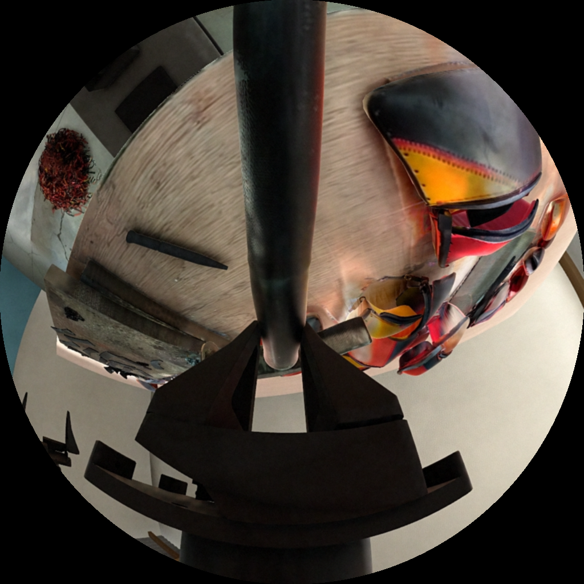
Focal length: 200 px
farther from camera: the surface at (386,353) than the wooden board at (108,284)?
Yes
If you measured from the camera, would the surface at (266,442) or the red pouch at (426,360) be closer?
surface at (266,442)
Which sits closer to the camera, the surface at (136,345) or the surface at (227,447), in this frame?
surface at (227,447)
whats closer to the camera the surface at (88,302) or the surface at (379,380)
surface at (88,302)
What is the depth value of the surface at (506,324) (cm)? Digits only.
71.2
Distance, the surface at (88,302) to the red pouch at (426,360) (cm)? Digits only.
38.6
